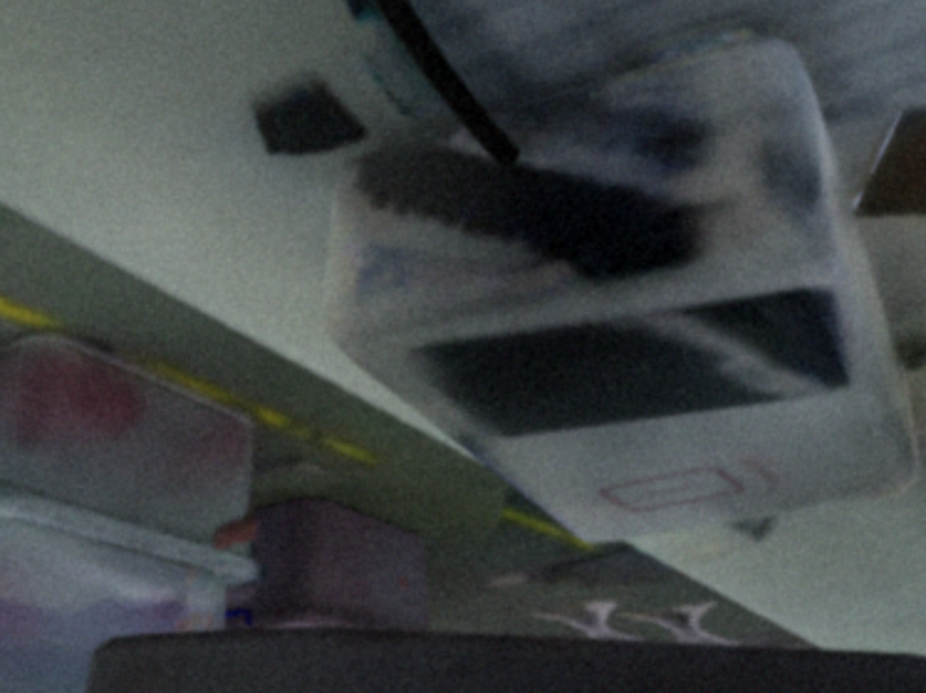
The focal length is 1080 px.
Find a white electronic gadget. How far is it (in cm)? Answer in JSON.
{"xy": [689, 243], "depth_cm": 12.8}
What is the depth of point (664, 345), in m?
0.15
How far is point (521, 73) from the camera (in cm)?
14.4
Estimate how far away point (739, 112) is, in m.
0.13
